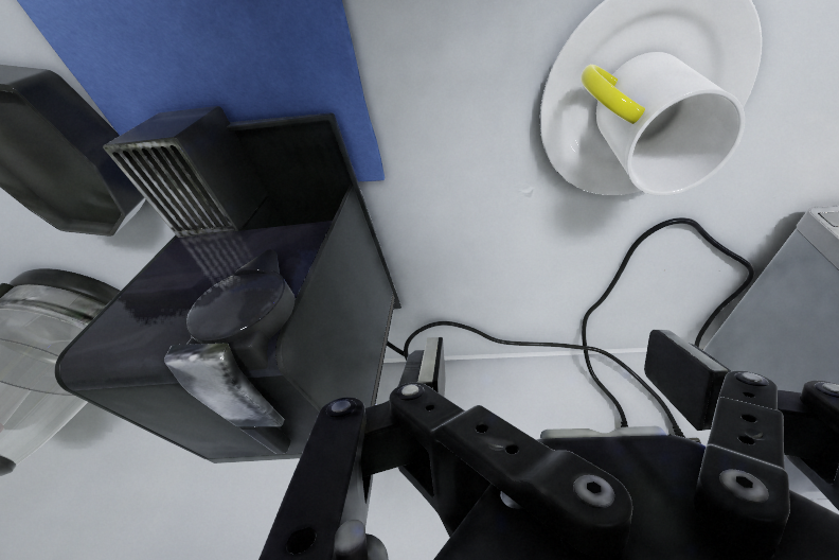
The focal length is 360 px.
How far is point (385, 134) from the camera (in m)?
0.37
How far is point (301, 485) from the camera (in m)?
0.07
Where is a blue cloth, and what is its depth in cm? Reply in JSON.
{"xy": [159, 56], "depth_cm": 31.2}
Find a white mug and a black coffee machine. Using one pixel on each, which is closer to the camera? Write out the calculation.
White mug: pixel (650, 110), depth ≈ 25.7 cm
Black coffee machine: pixel (186, 357), depth ≈ 22.1 cm
Depths: 22.1 < 25.7
Closer: black coffee machine
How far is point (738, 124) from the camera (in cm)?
26.1
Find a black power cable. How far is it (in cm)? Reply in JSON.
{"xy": [735, 256], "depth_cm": 47.7}
